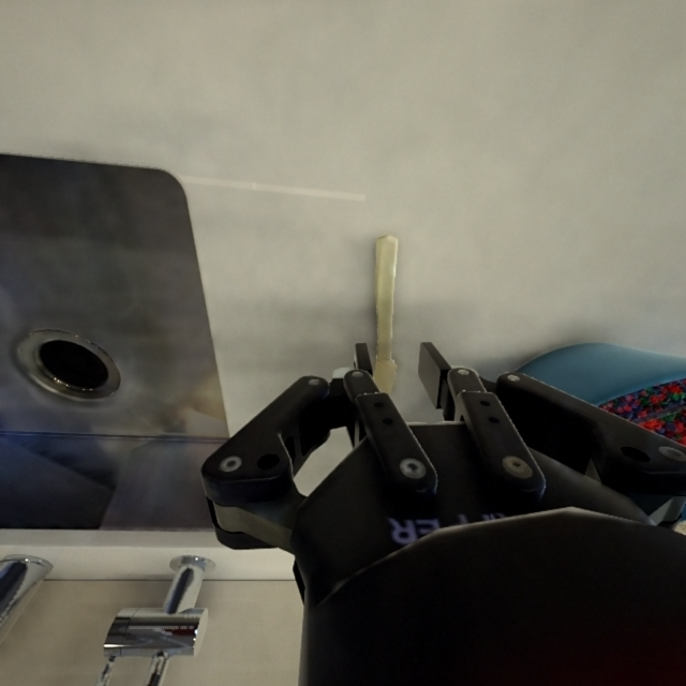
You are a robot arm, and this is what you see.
<question>What distance separates the knife at (387, 277) from the camera, in cm? Round it. Answer in JSON.</question>
<answer>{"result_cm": 17}</answer>
<question>the depth at the spot at (560, 378), in cm? Round it. Answer in JSON.</question>
<answer>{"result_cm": 17}</answer>
<question>depth from camera for the spot at (512, 114)
Report lengths in cm. Round it. Answer in JSON.</question>
<answer>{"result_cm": 13}</answer>
<question>What's the range from the camera to the spot at (498, 138), in cm? Round it. Answer in JSON.</question>
<answer>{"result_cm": 14}</answer>
<question>If I'm looking through this camera, how far away is the spot at (512, 160), in cm? Round it. Answer in JSON.</question>
<answer>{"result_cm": 14}</answer>
<question>Could you work out the distance between the spot at (512, 114) and the spot at (438, 46), in cm? Round it. Answer in JSON.</question>
<answer>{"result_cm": 4}</answer>
